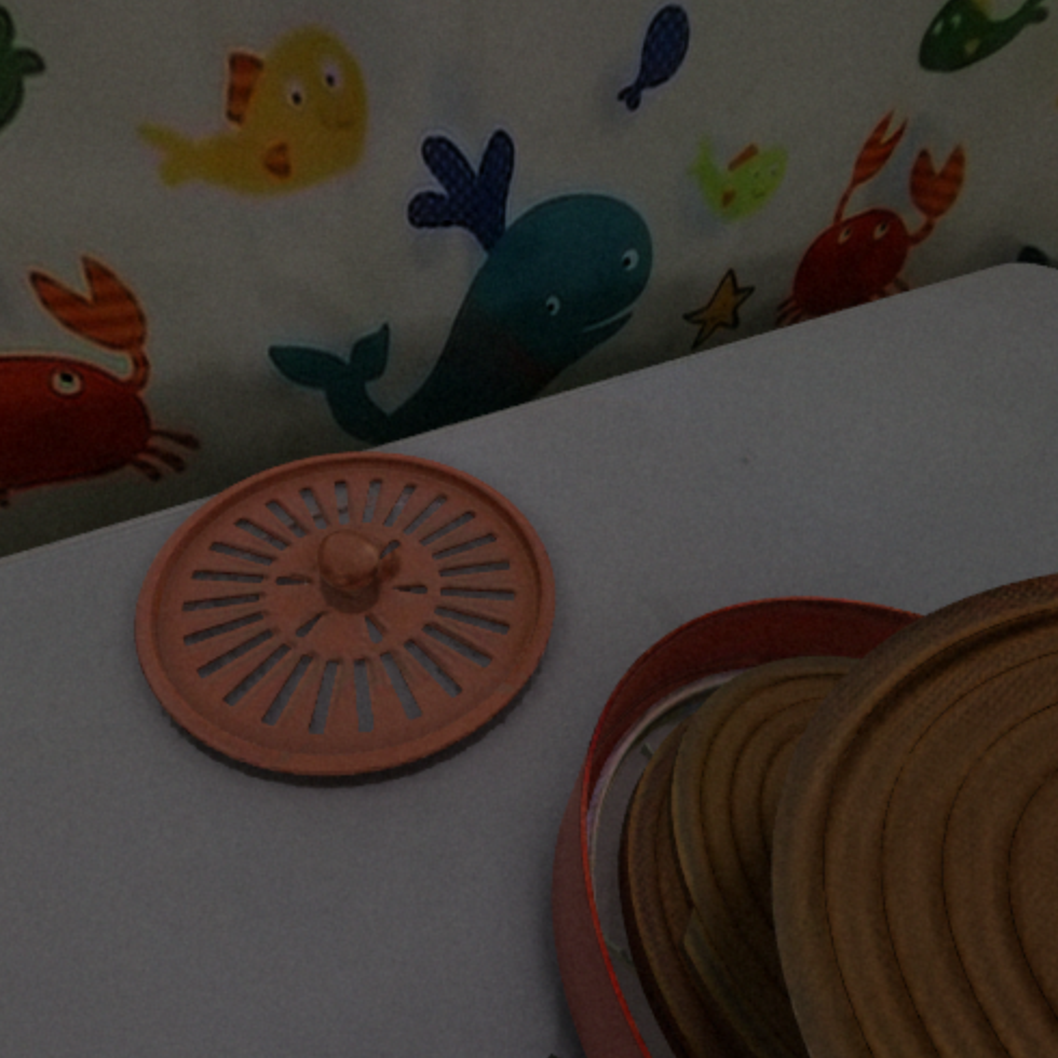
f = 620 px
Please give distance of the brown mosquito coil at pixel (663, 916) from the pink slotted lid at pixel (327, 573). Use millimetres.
152 mm
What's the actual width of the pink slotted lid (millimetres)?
157 mm
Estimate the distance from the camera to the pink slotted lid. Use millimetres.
232 mm
